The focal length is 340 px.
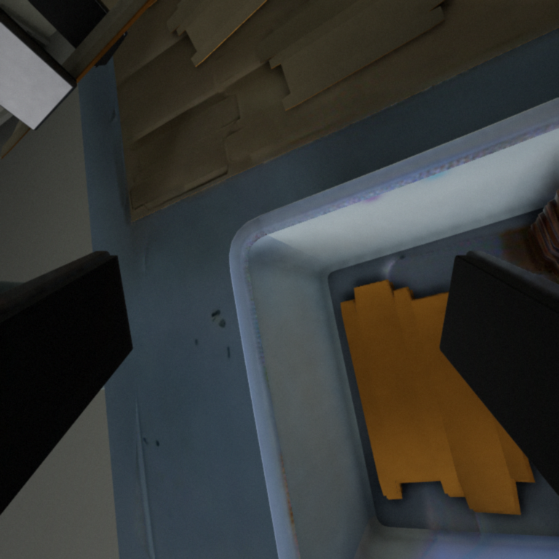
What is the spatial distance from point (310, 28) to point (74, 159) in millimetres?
1768

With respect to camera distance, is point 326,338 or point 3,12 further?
point 326,338

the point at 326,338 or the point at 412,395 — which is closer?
the point at 412,395

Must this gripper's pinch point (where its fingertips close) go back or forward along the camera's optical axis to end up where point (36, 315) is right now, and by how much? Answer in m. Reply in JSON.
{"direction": "back", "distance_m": 0.034}

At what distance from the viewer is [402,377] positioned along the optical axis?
22.1 centimetres

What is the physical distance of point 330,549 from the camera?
183 mm

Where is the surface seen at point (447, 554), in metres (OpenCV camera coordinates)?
(0.096, 0.158, 0.197)

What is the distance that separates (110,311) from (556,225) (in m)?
0.19

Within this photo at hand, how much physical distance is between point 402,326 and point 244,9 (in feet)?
1.02

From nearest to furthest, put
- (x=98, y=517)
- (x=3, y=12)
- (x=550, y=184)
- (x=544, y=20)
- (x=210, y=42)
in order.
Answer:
(x=3, y=12)
(x=550, y=184)
(x=544, y=20)
(x=210, y=42)
(x=98, y=517)

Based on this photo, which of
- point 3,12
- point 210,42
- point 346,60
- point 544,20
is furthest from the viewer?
point 210,42

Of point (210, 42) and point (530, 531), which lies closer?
point (530, 531)

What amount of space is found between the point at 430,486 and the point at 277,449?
0.373 feet

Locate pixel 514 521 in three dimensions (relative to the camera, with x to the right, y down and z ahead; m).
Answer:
(0.133, 0.137, 0.194)

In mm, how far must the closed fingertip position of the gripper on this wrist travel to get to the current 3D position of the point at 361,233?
123

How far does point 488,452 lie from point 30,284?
0.23 metres

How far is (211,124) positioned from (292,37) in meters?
0.10

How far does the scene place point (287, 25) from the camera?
287 mm

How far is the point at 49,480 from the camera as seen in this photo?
1541mm

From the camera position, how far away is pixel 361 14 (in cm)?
25.4

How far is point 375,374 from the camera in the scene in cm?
22.7

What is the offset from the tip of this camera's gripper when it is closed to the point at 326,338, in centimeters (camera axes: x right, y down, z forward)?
(3.1, 3.5, 14.6)

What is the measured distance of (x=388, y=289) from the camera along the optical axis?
230 mm

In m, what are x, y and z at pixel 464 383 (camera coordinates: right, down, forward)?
(0.110, 0.062, 0.205)

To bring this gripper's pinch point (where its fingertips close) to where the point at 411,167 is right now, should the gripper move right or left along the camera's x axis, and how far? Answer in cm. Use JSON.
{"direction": "right", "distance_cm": 5.7}

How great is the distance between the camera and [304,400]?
20.0cm

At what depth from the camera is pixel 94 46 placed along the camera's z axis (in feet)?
0.46
